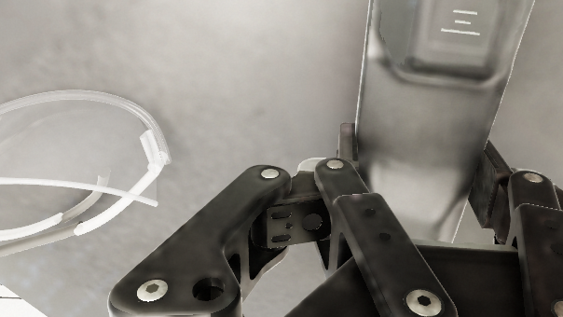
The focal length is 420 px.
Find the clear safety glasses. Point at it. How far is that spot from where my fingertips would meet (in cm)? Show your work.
Where the fingertips would meet: pixel (406, 145), depth ≈ 17.1 cm
Clear safety glasses: pixel (21, 151), depth ≈ 17.0 cm
Ahead = object depth - fingertip depth = 17.0 - 17.1 = -0.1 cm
Right of the fingertips ≈ -15.5 cm
Down from the fingertips ≈ 0.2 cm
Distance = √(ahead² + right² + down²) = √((-0.1)² + (-15.5)² + 0.2²) = 15.5 cm
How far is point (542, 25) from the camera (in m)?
0.170
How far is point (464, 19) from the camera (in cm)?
11.2
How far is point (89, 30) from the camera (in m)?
0.180
